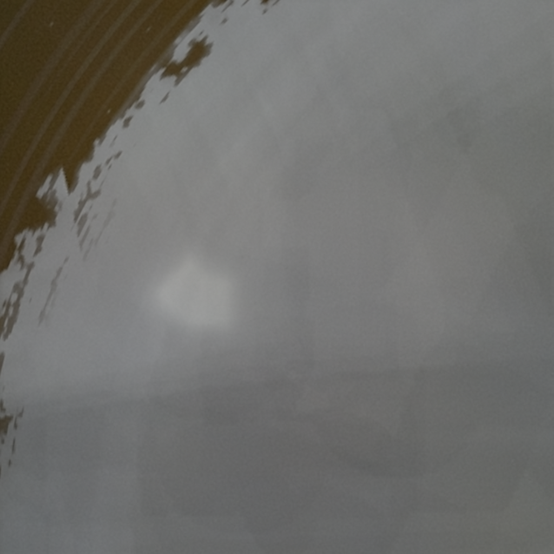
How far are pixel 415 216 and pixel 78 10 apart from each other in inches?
2.01

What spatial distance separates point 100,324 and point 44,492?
0.03 m

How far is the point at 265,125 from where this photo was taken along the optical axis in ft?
0.29

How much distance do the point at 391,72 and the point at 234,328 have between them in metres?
0.04

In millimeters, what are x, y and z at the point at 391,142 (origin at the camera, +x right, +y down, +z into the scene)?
(16, -18, 88)

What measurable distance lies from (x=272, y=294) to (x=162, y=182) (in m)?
0.02

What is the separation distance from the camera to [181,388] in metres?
0.09

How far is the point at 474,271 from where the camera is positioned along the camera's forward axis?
0.295 ft

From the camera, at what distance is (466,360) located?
91 mm

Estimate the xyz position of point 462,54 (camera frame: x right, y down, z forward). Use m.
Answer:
(0.025, -0.030, 0.087)

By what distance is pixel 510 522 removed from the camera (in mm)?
93

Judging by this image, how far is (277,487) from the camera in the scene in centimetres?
9.2

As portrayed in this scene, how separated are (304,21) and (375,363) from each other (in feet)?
0.16

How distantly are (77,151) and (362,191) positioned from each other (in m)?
0.04

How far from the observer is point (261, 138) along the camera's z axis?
0.288 ft

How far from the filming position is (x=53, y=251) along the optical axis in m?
0.09

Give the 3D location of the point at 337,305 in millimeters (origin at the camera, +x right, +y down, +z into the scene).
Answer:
(8, 4, 90)

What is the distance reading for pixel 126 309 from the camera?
0.09 meters
